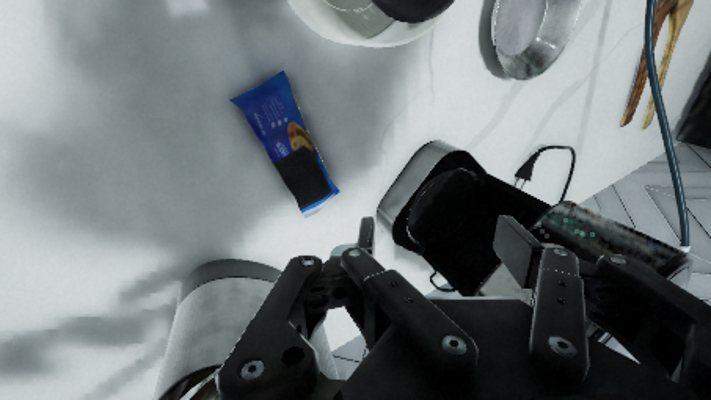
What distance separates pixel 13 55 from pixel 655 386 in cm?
33.6

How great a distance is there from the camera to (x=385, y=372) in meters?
0.070

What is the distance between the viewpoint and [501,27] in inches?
13.08

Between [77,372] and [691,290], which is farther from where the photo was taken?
[691,290]

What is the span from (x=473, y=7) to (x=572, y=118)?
11.87 inches

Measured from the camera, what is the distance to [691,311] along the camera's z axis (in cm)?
7.8

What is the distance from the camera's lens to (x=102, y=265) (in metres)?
0.273

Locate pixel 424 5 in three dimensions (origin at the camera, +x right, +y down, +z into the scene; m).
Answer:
(0.045, -0.121, 0.184)

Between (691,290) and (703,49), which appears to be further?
(703,49)

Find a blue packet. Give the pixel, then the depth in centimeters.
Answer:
(264, 104), 25.5 centimeters

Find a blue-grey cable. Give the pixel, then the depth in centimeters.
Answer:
(649, 24), 34.0 centimeters

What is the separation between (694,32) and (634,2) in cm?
24.7

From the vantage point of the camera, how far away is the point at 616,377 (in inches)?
2.54

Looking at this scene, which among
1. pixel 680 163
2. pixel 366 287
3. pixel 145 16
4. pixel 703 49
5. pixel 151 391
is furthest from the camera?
pixel 680 163

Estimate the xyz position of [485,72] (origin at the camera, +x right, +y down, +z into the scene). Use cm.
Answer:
(16.4, -15.4, 35.5)

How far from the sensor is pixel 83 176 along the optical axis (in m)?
0.238

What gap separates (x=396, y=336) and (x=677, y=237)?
744 millimetres

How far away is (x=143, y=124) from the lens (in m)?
0.238

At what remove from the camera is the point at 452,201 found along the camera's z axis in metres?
0.373
